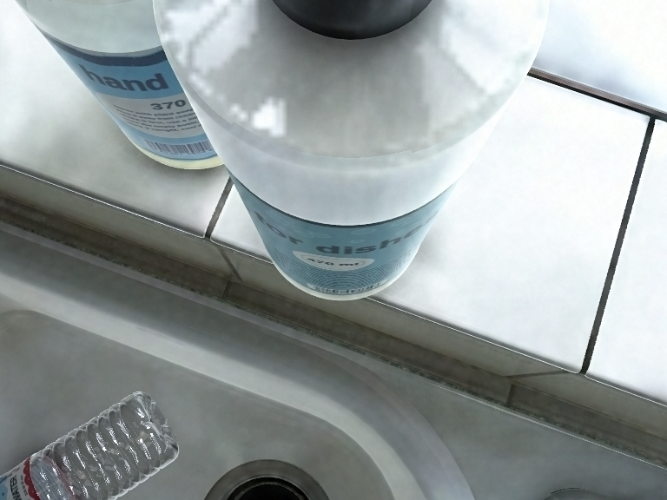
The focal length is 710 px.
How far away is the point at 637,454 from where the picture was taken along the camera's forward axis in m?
0.351

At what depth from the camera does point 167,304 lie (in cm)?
36.6

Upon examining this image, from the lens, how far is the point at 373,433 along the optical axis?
1.280 feet

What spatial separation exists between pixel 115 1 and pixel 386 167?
3.83 inches

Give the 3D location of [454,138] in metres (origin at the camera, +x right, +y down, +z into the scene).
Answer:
(0.018, -0.017, 0.105)

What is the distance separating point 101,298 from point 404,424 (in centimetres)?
17.0

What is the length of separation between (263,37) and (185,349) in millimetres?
328

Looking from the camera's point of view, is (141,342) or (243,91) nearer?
(243,91)

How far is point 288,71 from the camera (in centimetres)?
10.3

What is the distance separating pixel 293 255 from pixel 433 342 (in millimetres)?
149

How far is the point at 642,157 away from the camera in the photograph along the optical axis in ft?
0.939

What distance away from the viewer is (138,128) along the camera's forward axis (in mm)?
239

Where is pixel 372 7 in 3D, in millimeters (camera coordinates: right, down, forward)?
(5, -32, 93)

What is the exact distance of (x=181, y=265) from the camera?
0.368 m

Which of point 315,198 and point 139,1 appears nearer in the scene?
point 315,198

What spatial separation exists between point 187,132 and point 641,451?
10.60 inches

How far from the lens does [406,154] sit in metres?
0.104

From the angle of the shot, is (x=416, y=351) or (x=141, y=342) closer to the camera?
(x=416, y=351)

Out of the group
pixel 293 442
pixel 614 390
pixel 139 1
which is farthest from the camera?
pixel 293 442

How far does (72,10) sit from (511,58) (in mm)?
113

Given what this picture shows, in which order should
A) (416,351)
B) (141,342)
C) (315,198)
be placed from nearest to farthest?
(315,198)
(416,351)
(141,342)

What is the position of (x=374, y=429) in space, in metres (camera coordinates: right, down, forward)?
(0.021, 0.093, 0.368)

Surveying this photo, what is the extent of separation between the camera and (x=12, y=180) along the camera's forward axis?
0.317 metres
